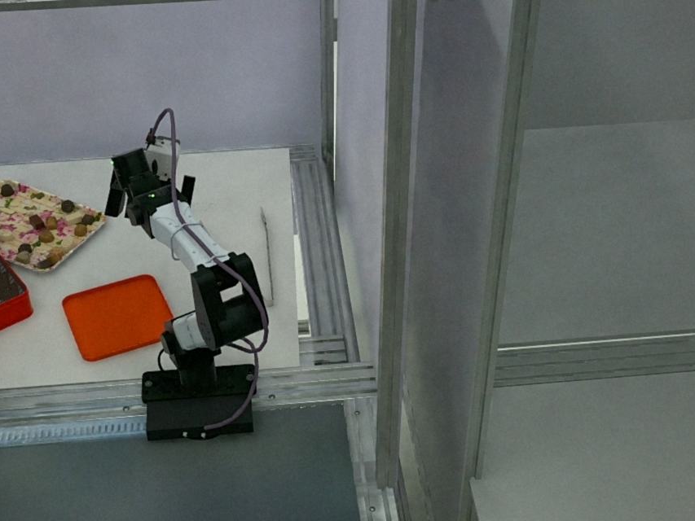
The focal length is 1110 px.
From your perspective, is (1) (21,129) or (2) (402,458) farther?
(2) (402,458)

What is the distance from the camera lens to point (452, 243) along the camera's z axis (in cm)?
174.6

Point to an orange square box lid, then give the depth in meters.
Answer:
(102,330), 2.100 meters

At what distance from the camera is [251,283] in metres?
1.640

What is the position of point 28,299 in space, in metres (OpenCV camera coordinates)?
(-0.609, 0.076, 2.114)

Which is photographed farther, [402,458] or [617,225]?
[402,458]

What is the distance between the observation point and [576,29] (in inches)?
98.83

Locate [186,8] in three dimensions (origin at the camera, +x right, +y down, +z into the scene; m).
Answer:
(-0.345, -0.539, 2.368)

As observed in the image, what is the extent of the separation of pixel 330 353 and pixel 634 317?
1.932ft

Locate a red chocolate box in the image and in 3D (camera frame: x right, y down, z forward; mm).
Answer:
(6, 318), at (-646, 111, 2097)

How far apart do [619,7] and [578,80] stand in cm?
19.5

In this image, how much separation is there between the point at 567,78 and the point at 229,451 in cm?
125.3

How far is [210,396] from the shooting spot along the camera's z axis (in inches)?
76.40

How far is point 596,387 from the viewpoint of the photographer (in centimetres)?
198.9

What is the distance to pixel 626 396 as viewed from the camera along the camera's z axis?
1.973m

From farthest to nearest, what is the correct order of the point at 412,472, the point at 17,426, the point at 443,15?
the point at 412,472 > the point at 17,426 > the point at 443,15

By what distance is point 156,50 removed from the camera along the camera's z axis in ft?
7.952

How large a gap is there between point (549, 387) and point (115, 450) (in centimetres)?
77.1

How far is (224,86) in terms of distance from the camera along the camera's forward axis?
8.206 feet
